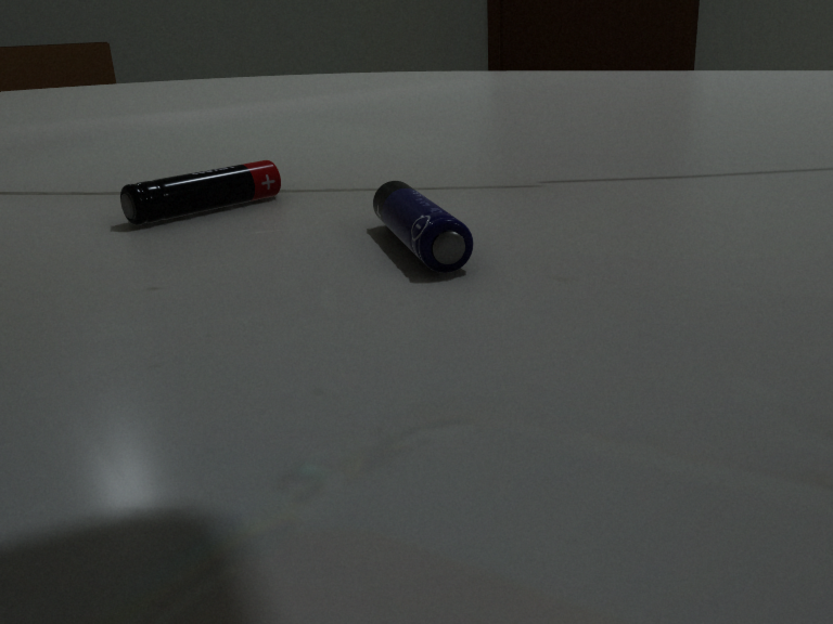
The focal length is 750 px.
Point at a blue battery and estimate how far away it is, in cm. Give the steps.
Position in the image: (421, 220)
Opposite edges: (404, 244), (439, 206)
Apparent span = sqrt((439 - 404)**2 + (244 - 206)**2) = 52 px
Actual span ~ 1.0 cm
Depth = focal length * actual span / apparent span = 750 * 1.0 / 52 = 14.4 cm
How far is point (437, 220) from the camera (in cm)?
13.5
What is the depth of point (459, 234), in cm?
13.5
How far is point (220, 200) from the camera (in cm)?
19.8
